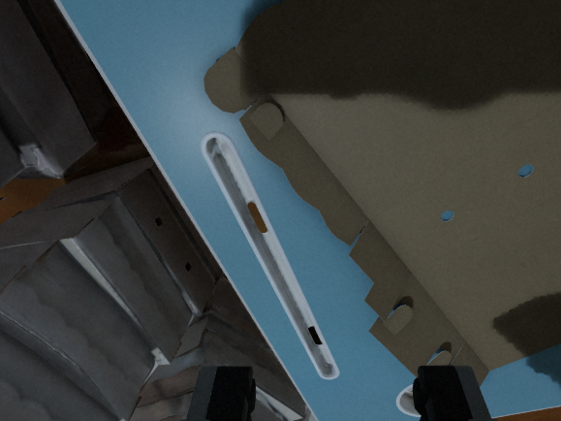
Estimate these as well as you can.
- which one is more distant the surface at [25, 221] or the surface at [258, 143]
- My answer is the surface at [25, 221].
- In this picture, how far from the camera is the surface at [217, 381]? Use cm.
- It's 9.8 cm away.
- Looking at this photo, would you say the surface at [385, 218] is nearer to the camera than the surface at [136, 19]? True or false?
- False.
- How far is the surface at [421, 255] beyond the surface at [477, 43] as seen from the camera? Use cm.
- That's about 7.4 cm.
